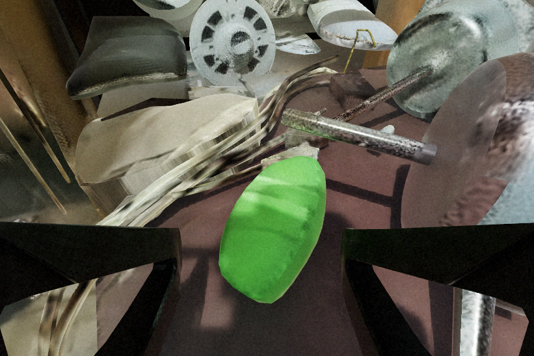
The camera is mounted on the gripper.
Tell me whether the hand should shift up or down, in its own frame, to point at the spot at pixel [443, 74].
Up.
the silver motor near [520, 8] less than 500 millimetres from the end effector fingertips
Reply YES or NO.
YES.
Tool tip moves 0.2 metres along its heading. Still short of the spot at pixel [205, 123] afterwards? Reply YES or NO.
NO.
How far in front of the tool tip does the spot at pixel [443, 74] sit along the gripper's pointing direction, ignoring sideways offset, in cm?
About 12 centimetres.
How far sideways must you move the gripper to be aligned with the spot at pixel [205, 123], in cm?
3 centimetres to the left.
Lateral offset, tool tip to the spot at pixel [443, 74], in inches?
5 inches to the right.
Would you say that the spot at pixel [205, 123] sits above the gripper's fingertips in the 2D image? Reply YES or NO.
YES.
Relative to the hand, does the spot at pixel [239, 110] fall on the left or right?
Left.
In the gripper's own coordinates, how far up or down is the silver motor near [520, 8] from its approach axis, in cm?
11 centimetres up.
